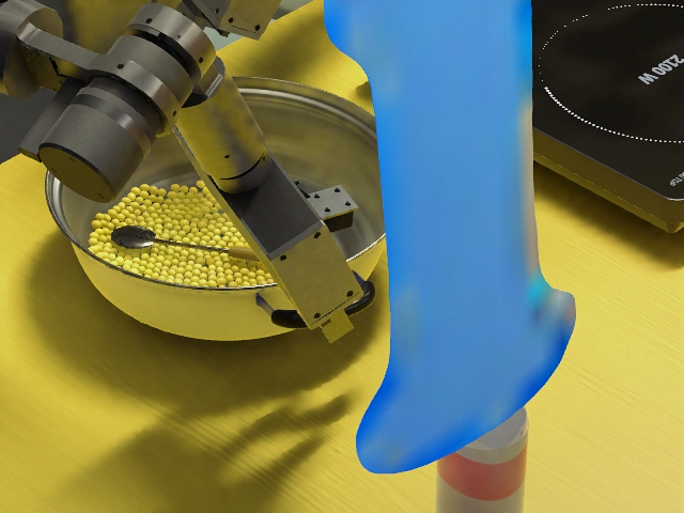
From this vantage point, how far off is the spot at pixel column 134, row 5?
About 2.22 meters.

Next, the distance between the spot at pixel column 659, row 3 and the spot at pixel column 267, row 363.
Best guess: 0.55 meters.

The spot at pixel column 183, row 417 and the spot at pixel column 656, row 282: distance?
About 0.40 meters apart.

the depth at the spot at pixel column 658, row 206?
Its depth is about 1.98 meters.

the depth at the spot at pixel column 509, row 486?
That's 1.63 meters.

Give me the depth of the spot at pixel column 656, row 282.
Somewhere near 1.97 meters.

